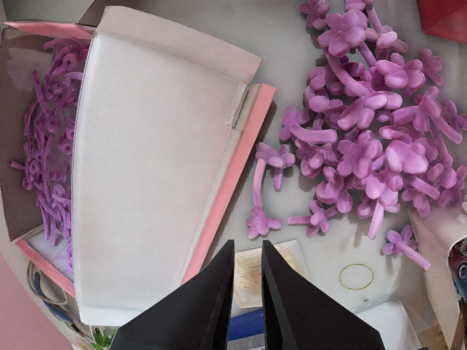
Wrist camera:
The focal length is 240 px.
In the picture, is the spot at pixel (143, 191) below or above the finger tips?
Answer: The spot at pixel (143, 191) appears above the finger tips in the picture.
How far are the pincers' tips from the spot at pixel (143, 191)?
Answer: The separation between the fingertips and the spot at pixel (143, 191) measures 0.125 metres.
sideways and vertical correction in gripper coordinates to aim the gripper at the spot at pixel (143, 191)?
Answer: Aligning the claw with the spot at pixel (143, 191) in the gripper's own frame takes 0.091 metres to the left and 0.016 metres down.
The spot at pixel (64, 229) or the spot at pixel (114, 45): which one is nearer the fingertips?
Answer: Between the spot at pixel (64, 229) and the spot at pixel (114, 45), the end effector is closest to the spot at pixel (114, 45).
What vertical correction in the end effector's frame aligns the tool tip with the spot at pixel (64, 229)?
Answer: The up/down move of the end effector in its own frame that lines it up with the spot at pixel (64, 229) is 0.104 metres down.
